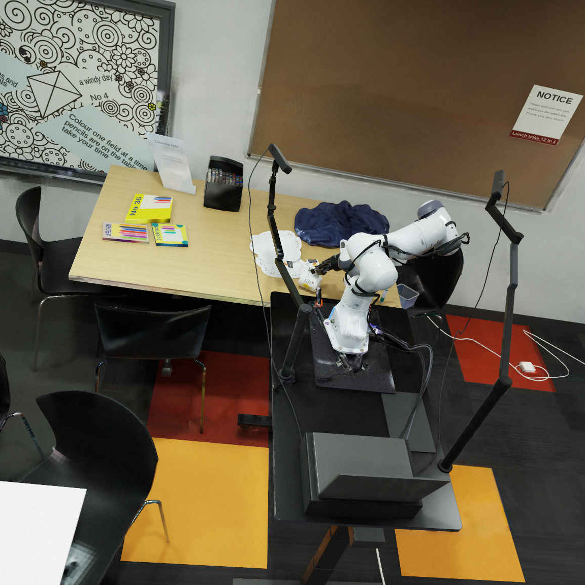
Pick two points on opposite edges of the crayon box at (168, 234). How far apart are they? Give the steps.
True size ~ 15.3 cm
Opposite edges: (153, 234), (186, 235)
Size in pixels = sqrt((186 - 153)**2 + (235 - 234)**2) = 33 px
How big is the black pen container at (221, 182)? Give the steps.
True size ~ 26.6 cm
Opposite edges: (220, 210), (227, 157)
Size in pixels = sqrt((227 - 220)**2 + (210 - 157)**2) = 53 px
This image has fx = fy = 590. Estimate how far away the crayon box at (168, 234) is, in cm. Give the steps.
Depth = focal length * true size / size in pixels = 590 * 15.3 / 33 = 273.5 cm
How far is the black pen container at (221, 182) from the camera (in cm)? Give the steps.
Depth = focal length * true size / size in pixels = 590 * 26.6 / 53 = 296.1 cm
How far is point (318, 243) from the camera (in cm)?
298.0
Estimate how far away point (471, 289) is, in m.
3.892
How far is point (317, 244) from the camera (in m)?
2.984
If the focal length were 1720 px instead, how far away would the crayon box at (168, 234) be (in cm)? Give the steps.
Depth = focal length * true size / size in pixels = 1720 * 15.3 / 33 = 797.5 cm
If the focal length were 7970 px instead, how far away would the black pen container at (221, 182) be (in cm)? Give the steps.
Depth = focal length * true size / size in pixels = 7970 * 26.6 / 53 = 4000.0 cm
